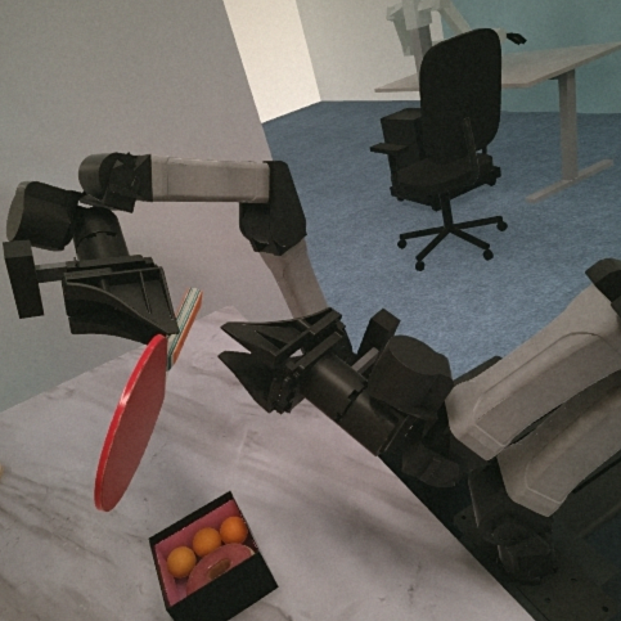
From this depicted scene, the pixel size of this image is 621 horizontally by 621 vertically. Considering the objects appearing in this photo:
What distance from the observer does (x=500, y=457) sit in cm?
57.8

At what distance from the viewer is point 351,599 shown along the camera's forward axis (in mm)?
646

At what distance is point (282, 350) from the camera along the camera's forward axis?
52.1 cm

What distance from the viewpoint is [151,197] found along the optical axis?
2.095 ft

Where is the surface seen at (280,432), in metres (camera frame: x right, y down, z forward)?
(-0.054, 0.222, 0.952)

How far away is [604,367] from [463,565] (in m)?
0.335

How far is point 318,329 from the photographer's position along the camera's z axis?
0.549 meters

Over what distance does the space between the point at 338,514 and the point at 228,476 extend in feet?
0.737

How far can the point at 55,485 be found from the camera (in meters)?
1.000

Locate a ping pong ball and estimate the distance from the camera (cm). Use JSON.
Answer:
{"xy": [205, 539], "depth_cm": 72.4}

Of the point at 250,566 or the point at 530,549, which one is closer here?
the point at 530,549

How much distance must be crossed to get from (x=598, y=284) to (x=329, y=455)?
0.533 meters

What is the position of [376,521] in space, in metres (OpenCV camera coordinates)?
(0.092, 0.297, 0.734)

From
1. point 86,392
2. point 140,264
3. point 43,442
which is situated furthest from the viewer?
point 86,392

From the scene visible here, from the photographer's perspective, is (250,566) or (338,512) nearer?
(250,566)

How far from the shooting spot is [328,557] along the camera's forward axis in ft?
2.316

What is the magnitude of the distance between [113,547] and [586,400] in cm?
72.2

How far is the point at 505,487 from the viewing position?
0.547 metres
